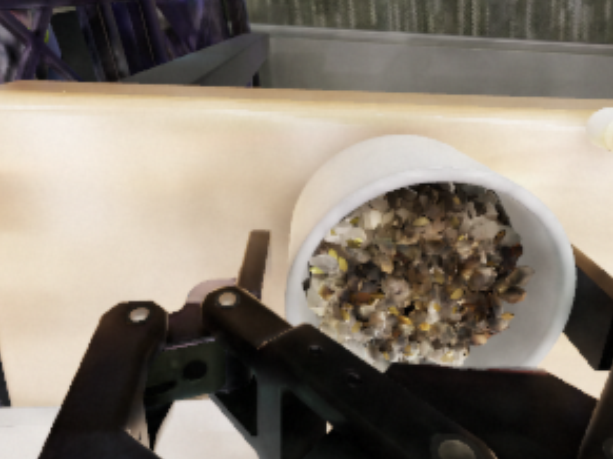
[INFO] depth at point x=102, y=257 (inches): 8
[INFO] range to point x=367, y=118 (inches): 7
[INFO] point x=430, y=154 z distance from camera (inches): 5
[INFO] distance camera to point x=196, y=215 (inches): 7
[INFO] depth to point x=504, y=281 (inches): 6
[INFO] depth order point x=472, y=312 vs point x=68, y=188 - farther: point x=68, y=188
